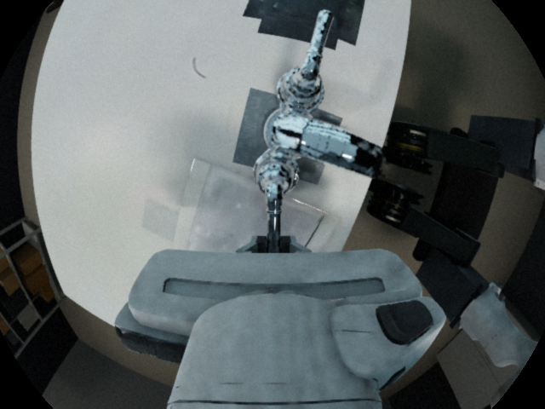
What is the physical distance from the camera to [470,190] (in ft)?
1.71

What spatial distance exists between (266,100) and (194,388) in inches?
10.14

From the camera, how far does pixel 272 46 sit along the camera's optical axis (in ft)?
0.66

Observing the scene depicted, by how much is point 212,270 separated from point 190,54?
0.26 metres

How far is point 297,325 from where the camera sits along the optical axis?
2.44 inches

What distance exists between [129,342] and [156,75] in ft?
0.97

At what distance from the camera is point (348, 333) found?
60 millimetres

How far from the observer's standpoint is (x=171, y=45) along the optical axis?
0.20 metres

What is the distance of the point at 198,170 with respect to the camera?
255 millimetres

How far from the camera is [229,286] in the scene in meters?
0.12

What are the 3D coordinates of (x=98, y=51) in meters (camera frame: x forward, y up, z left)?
(0.185, 0.253, 0.288)

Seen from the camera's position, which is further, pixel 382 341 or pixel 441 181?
pixel 441 181

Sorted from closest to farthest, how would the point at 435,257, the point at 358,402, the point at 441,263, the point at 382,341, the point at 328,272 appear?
the point at 358,402
the point at 382,341
the point at 328,272
the point at 441,263
the point at 435,257

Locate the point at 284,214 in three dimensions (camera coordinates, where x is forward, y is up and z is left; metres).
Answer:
(0.274, -0.013, -0.016)

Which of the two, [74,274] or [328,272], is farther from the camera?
[74,274]

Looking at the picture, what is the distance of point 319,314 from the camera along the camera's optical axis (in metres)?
0.07

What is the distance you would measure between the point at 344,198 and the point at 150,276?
24.0 cm

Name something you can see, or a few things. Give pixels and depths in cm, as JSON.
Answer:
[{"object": "chrome faucet handle", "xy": [273, 180], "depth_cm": 18.3}]
